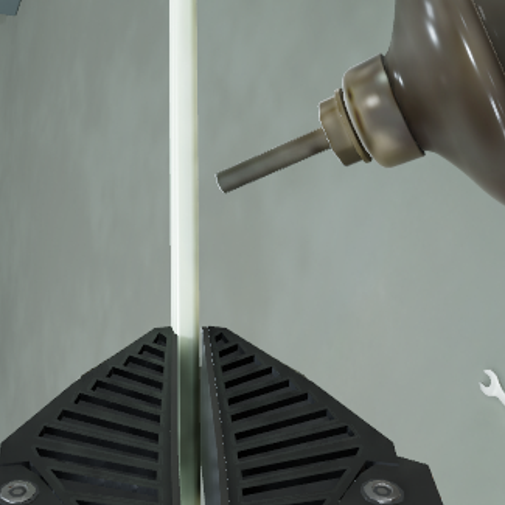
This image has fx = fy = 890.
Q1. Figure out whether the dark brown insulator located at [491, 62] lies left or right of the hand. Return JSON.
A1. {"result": "right"}

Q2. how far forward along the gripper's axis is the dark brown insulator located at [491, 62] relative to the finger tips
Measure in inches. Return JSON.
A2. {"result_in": 6.7}

